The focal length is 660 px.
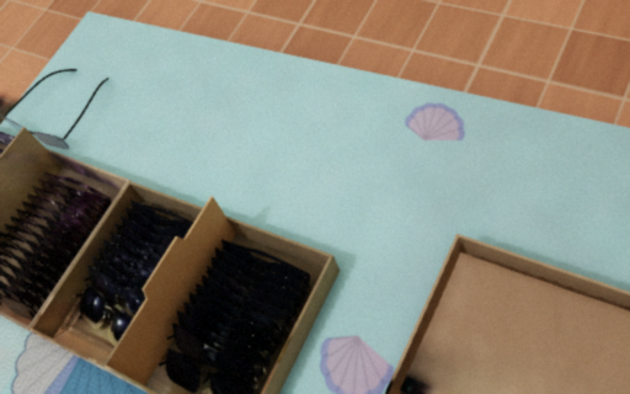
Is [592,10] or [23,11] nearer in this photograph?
[592,10]

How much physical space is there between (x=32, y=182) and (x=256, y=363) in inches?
18.03

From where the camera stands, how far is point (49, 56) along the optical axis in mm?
1158

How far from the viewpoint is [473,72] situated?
939mm

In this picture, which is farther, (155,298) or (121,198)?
(121,198)

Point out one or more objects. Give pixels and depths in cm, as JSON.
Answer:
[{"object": "sunglasses", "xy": [51, 140], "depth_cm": 101.5}]

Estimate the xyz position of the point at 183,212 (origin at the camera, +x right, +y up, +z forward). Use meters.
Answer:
(-0.179, -0.021, 0.899)

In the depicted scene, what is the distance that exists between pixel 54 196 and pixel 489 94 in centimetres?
63.2

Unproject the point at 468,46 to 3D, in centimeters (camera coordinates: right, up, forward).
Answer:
(22.5, 22.1, 96.5)

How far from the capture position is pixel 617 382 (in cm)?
63.5

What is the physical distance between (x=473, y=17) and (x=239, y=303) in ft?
1.816

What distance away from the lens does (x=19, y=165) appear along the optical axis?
3.046 ft

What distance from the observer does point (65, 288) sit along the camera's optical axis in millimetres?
848

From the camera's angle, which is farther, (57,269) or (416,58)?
(416,58)

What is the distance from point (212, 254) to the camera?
834mm

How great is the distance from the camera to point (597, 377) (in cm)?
64.2

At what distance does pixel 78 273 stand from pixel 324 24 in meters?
0.533

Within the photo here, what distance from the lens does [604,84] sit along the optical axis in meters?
0.881
